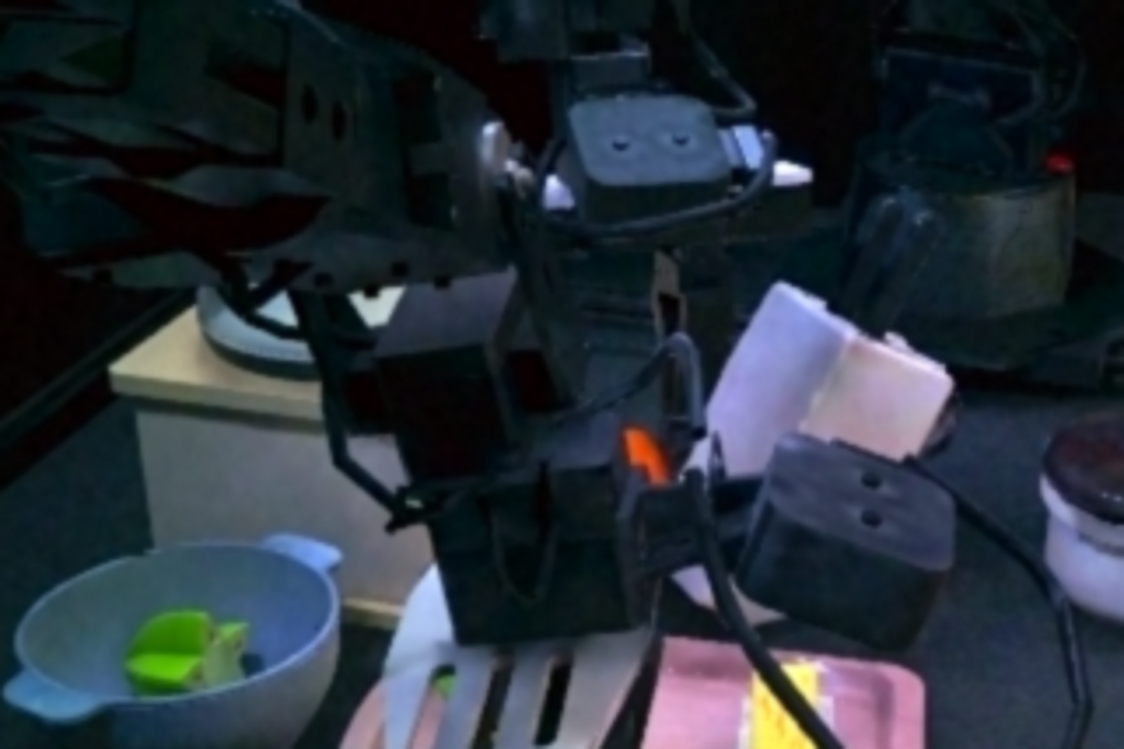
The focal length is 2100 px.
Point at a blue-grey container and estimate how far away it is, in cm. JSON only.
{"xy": [292, 589], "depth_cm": 87.1}
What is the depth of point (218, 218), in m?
0.370
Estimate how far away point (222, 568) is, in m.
0.878
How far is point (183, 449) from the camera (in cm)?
90.9
